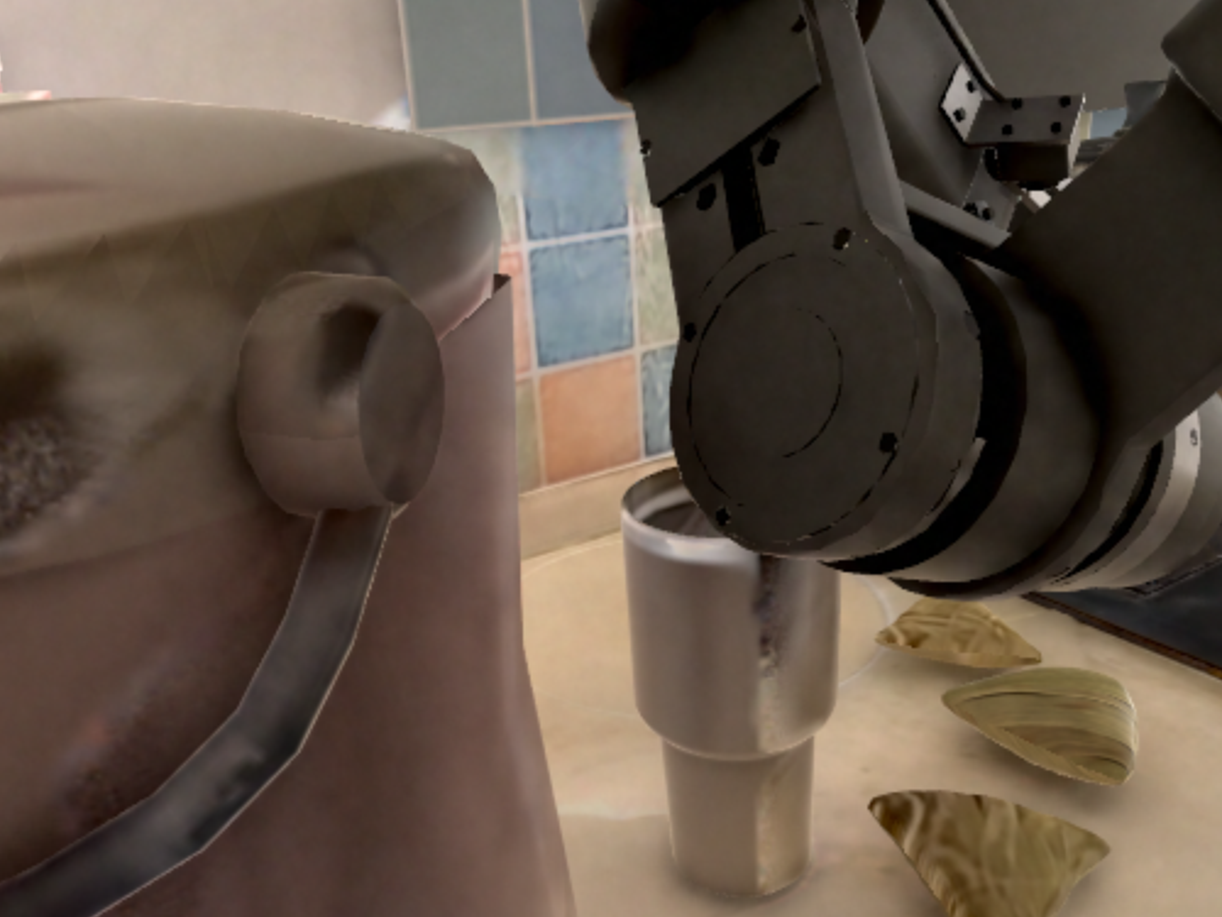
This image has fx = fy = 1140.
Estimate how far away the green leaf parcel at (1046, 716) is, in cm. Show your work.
Actual size ≈ 10.3 cm
Endpoints: (943, 693), (1138, 737)
Size in pixels = sqrt((1138 - 943)^2 + (737 - 693)^2) = 200 px
Distance = focal length * actual size / size in pixels = 1140 * 10.3 / 200 = 58.7 cm
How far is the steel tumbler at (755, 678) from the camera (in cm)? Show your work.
Actual size ≈ 9.2 cm
Endpoints: (633, 687), (837, 673)
Size in pixels = sqrt((837 - 633)^2 + (687 - 673)^2) = 204 px
Distance = focal length * actual size / size in pixels = 1140 * 9.2 / 204 = 51.4 cm
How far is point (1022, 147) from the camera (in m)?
0.394
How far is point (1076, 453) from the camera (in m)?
0.225
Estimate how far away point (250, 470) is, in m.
0.201
